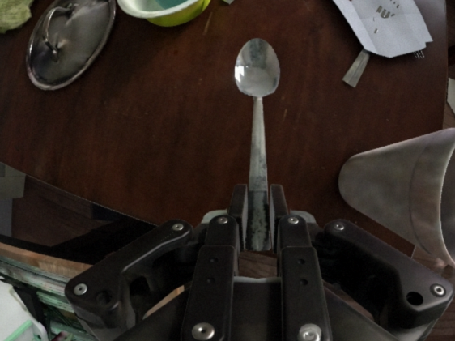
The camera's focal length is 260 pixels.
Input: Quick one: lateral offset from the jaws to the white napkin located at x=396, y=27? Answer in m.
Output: The lateral move that lines the hand up with the white napkin located at x=396, y=27 is 0.195 m to the right.
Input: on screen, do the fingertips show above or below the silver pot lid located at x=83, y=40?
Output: In the image, the fingertips are below the silver pot lid located at x=83, y=40.
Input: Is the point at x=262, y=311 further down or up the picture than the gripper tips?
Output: In the picture, the point at x=262, y=311 appears further down.
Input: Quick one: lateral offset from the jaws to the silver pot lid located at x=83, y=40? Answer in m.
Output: The lateral move that lines the hand up with the silver pot lid located at x=83, y=40 is 0.257 m to the left.
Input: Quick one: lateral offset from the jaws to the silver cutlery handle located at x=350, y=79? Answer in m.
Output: The lateral move that lines the hand up with the silver cutlery handle located at x=350, y=79 is 0.115 m to the right.
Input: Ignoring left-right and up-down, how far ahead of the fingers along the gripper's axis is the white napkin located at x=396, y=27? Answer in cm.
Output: Measured along the approach axis, the fingertips are short of the white napkin located at x=396, y=27 by 21.7 cm.
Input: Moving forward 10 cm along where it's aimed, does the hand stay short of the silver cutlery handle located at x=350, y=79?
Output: Yes
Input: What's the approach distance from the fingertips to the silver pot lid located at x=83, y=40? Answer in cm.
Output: Ignoring sideways offset, the silver pot lid located at x=83, y=40 is ahead of the fingertips along the approach axis by 20.7 cm.
